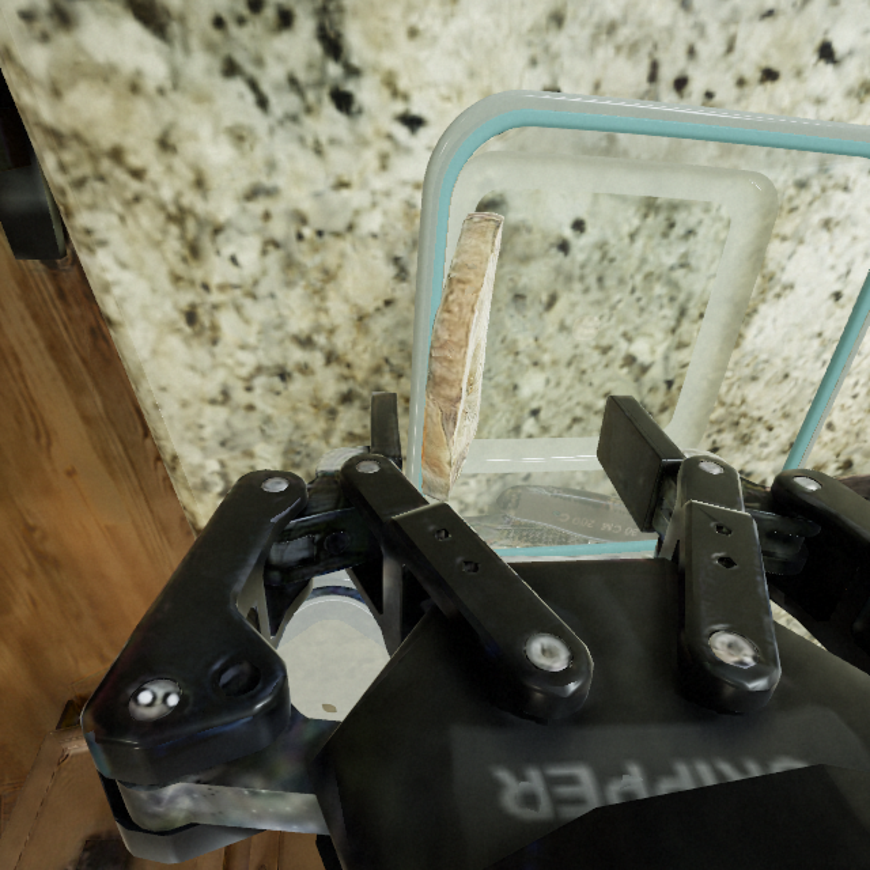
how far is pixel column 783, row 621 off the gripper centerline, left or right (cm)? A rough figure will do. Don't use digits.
Twenty-two centimetres right.
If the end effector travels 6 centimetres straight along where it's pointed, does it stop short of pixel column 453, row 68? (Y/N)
Y.
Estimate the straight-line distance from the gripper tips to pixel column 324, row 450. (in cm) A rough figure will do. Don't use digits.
Eleven centimetres.
